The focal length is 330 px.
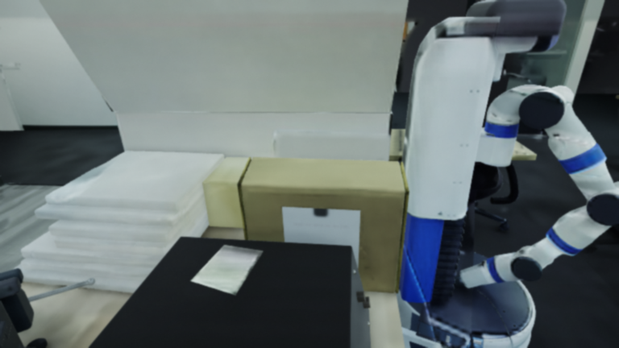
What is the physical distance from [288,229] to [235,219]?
0.976 feet

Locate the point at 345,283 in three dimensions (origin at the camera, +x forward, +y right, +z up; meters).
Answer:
(0.485, 0.053, -0.162)

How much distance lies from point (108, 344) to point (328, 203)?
1.224 feet

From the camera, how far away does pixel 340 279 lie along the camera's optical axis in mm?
494

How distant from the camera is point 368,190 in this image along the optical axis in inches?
22.60

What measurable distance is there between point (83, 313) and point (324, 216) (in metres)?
0.500

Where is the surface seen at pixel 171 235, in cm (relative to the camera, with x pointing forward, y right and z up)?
(70.4, -29.6, -13.2)

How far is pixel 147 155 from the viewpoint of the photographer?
99.6 cm

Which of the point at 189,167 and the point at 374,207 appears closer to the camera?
the point at 374,207

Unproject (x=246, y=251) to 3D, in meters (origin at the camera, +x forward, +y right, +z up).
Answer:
(0.557, -0.107, -0.132)

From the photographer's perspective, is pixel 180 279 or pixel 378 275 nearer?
pixel 180 279

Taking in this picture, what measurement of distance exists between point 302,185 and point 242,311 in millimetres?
234

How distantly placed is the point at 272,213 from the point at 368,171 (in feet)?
0.641

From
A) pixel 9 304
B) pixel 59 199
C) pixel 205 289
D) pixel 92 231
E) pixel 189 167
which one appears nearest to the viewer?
pixel 205 289

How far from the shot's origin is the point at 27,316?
1.812 feet

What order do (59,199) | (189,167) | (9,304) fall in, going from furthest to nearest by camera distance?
1. (189,167)
2. (59,199)
3. (9,304)

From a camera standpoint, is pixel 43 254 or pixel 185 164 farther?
pixel 185 164

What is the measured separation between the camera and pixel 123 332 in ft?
1.353

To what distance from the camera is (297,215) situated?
612mm

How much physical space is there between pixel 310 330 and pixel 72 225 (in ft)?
2.005

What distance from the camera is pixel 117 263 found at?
27.33 inches

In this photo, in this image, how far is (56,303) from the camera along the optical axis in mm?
655

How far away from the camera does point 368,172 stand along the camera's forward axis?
61.1 cm
